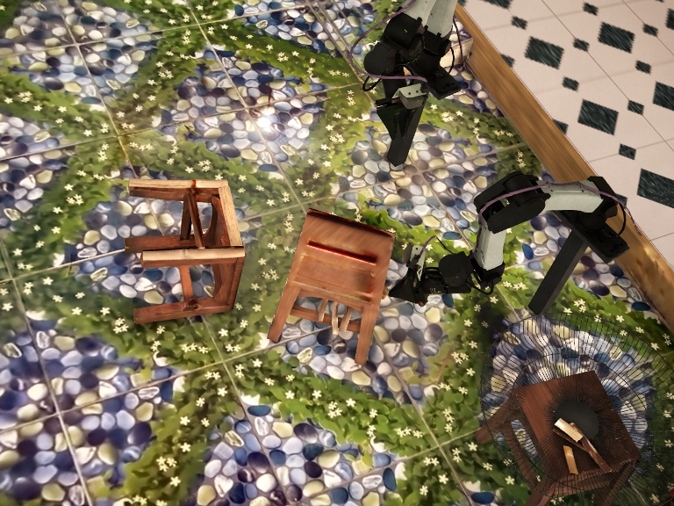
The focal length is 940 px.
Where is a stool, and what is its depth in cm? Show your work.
Pixel: (326, 244)
Opposite edges: (288, 273), (380, 298)
Apparent span = sqrt((380 - 288)^2 + (298 - 273)^2) = 95 px
Physical span ≈ 22.1 cm
Distance = focal length * physical span / apparent span = 940 * 22.1 / 95 = 218.7 cm
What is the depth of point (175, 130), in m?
2.726
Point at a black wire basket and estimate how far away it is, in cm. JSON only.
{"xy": [586, 422], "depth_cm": 205.8}
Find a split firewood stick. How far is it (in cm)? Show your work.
Pixel: (601, 463)
Opposite edges: (570, 423), (608, 471)
Apparent span = sqrt((608 - 570)^2 + (471 - 423)^2) = 61 px
Physical span ≈ 12.7 cm
Distance = focal length * physical span / apparent span = 940 * 12.7 / 61 = 195.7 cm
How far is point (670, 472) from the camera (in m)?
2.311
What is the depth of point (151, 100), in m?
2.782
